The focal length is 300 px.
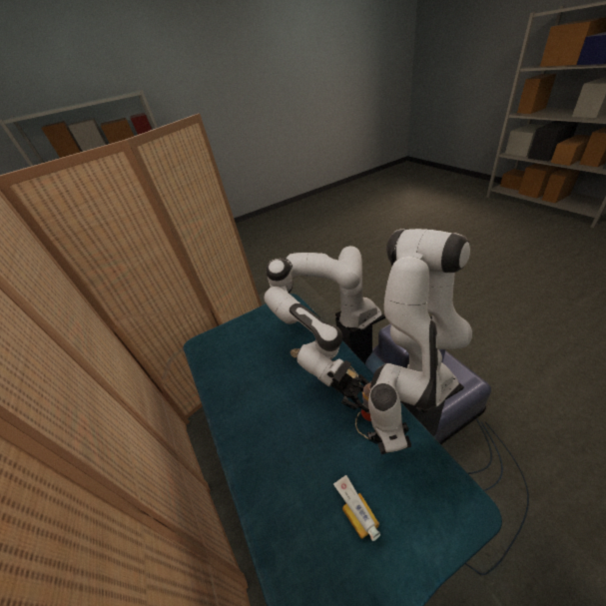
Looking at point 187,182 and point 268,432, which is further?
point 187,182

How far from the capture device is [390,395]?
2.596 ft

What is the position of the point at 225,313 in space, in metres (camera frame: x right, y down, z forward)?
(-0.523, 0.074, 2.026)

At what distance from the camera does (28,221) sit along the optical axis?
1150mm

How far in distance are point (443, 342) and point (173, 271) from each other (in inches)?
53.30

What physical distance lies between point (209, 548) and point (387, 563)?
2.418 feet

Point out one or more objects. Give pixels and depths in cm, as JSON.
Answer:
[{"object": "white toothpaste tube", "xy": [353, 499], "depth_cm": 94.9}]

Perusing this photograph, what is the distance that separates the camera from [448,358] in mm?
1746

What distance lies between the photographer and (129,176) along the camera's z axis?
1.310 meters

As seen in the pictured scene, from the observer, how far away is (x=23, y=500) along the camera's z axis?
19.93 inches

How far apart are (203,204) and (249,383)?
3.362 ft

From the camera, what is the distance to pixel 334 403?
125.5 centimetres

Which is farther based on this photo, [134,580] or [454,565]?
[454,565]

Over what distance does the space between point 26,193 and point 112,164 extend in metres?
0.318

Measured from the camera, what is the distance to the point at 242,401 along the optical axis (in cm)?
133.2

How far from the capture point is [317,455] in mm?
1109

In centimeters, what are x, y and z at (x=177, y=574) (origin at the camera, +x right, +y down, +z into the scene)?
(-36.1, 77.9, 87.2)

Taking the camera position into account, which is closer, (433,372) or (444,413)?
(433,372)
